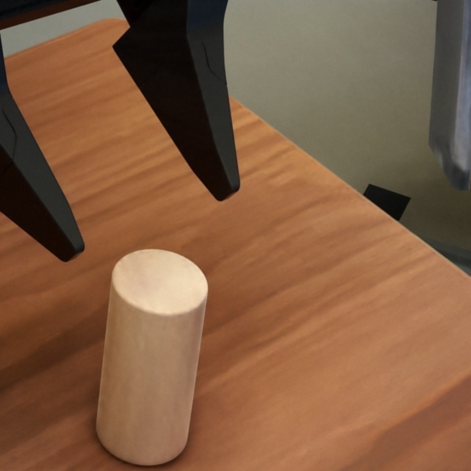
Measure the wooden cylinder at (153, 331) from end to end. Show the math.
Real span ≈ 7.2 cm
Opposite edges: (139, 464), (163, 250)
Apparent span = sqrt((163 - 139)^2 + (464 - 250)^2) = 215 px
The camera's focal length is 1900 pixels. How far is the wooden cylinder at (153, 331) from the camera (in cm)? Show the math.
Depth = focal length * real span / apparent span = 1900 * 7.2 / 215 = 63.6 cm
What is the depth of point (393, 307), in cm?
71.4
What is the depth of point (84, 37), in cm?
81.0
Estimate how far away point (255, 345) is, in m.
0.685
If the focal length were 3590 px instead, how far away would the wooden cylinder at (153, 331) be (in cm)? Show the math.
Depth = focal length * real span / apparent span = 3590 * 7.2 / 215 = 120.2 cm
